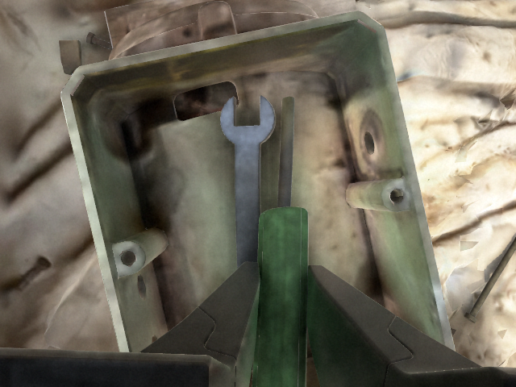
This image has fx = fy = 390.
To get the tool pointing straight at the thin metal rod, which way do I go and by how much?
A: 6.1 inches right, then 3.6 inches up
B: 6.1 inches left, then 3.6 inches up
C: 6.1 inches right, then 3.6 inches down
D: 6.1 inches left, then 3.6 inches down

C: 6.1 inches right, then 3.6 inches down

In image terms, is the small dark screw located at <90, 40> left of the end effector?
A: No
B: Yes

B: Yes

In the left-right direction, how far is the small wrench from the fingers?

0.3 inches left

Is the small wrench still farther away than 2 inches along the line the tool tip is pointing?
A: Yes
B: No

B: No

Should you shift left or right to be lined up with the small grey-brown block?
A: left
B: right

A: left

Using the camera on the wrist, should the hand be nudged up or down to point right at the small dark screw located at <90, 40>?
A: down
B: up

B: up

Robot, how far up or down in your own frame do you need to shift to line up with the small grey-brown block?
A: 2.8 inches up
B: 2.8 inches down

A: 2.8 inches up

